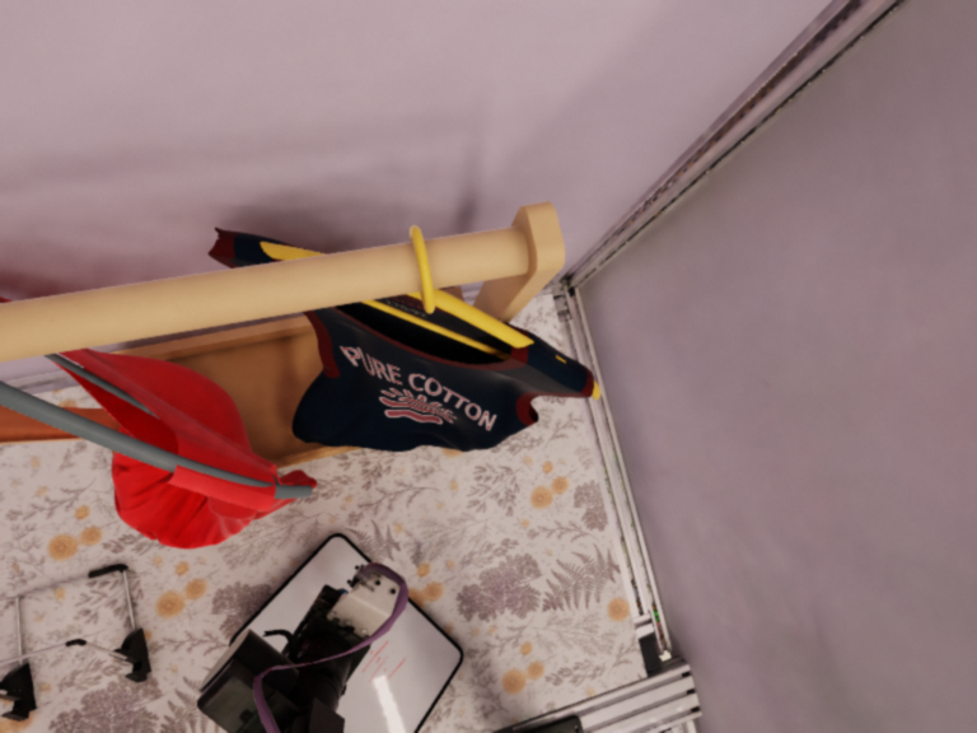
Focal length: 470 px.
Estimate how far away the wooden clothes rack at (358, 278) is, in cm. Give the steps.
True span ≈ 2.8 cm
Edges: (202, 273), (211, 327)
Span in pixels = √((211 − 202)² + (327 − 273)²) = 55 px
Depth = focal length × true span / span in pixels = 470 × 2.8 / 55 = 23.9 cm
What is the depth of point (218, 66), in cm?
26.3
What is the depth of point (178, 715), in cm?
71.2
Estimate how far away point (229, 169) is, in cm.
35.6
